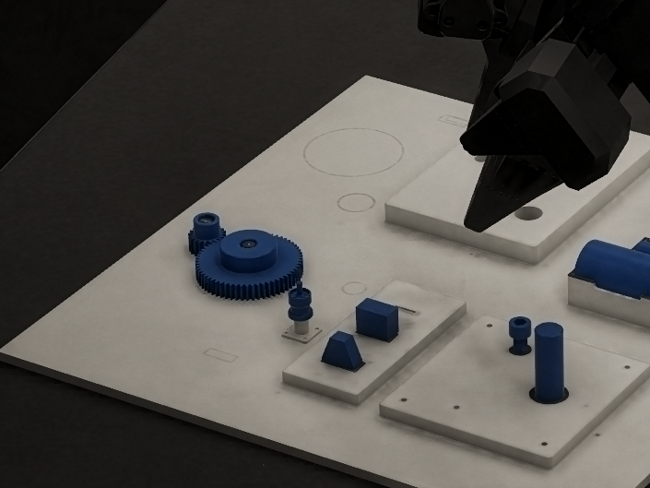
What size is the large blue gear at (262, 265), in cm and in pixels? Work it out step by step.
True size ≈ 6.3 cm
Opposite edges: (195, 265), (303, 265)
Size in the image = 303 - 195 = 108 px
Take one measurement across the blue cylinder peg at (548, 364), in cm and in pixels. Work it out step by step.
True size ≈ 4.5 cm
Opposite edges: (548, 322), (549, 402)
Size in the image = sqrt((549 - 548)^2 + (402 - 322)^2) = 80 px
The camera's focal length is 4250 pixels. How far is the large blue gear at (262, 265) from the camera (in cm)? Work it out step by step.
Depth = focal length * true size / size in the image = 4250 * 6.3 / 108 = 247.9 cm
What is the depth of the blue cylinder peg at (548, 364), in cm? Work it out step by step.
Depth = focal length * true size / size in the image = 4250 * 4.5 / 80 = 239.1 cm
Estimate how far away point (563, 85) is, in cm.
194.9
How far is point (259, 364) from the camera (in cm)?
239.6
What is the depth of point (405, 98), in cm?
267.7
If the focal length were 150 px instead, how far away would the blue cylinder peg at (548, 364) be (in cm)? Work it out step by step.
Depth = focal length * true size / size in the image = 150 * 4.5 / 80 = 8.4 cm
